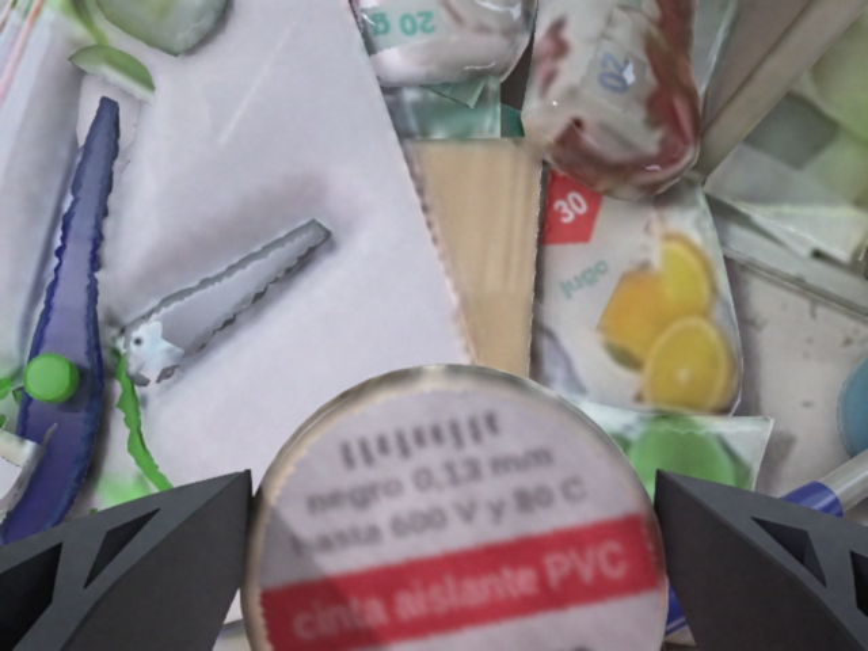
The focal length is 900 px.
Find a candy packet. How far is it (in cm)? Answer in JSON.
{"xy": [583, 117], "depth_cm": 23.9}
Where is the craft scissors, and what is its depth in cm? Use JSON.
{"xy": [69, 384], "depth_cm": 24.1}
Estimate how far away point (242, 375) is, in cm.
25.4
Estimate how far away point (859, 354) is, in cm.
28.7
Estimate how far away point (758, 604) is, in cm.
8.7
